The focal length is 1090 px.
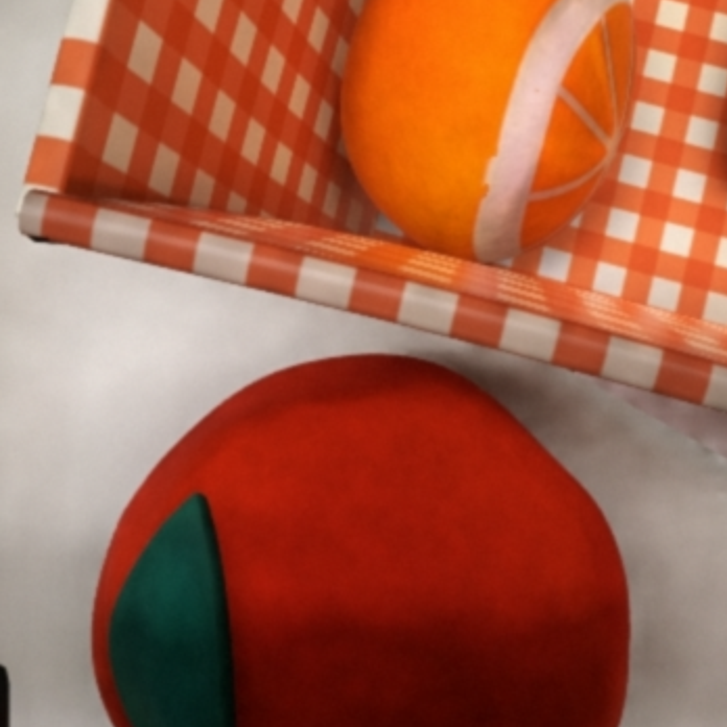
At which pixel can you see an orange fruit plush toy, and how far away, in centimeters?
(431,105), 15.1 centimeters

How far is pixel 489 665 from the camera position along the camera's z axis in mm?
132

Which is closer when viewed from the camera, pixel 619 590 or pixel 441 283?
pixel 441 283

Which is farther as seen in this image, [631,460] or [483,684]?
[631,460]

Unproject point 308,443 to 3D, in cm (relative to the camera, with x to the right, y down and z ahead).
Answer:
(-0.7, 1.1, 14.3)

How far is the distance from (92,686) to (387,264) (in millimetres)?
125

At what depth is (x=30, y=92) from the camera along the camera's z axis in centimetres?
21.5

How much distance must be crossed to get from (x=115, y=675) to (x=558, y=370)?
9.9 centimetres

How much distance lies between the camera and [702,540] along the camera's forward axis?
8.01 inches

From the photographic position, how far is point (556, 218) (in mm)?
169

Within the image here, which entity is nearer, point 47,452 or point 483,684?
point 483,684

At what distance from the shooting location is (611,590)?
0.15 metres

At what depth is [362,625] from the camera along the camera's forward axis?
13.0 centimetres

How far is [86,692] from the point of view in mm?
205

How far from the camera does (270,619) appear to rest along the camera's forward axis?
132mm

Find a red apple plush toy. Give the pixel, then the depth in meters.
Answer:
[274,627], 0.131 meters

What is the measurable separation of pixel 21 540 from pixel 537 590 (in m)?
0.11

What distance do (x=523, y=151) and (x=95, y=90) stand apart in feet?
0.22

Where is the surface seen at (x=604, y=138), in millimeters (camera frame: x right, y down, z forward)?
(38, -35, 167)
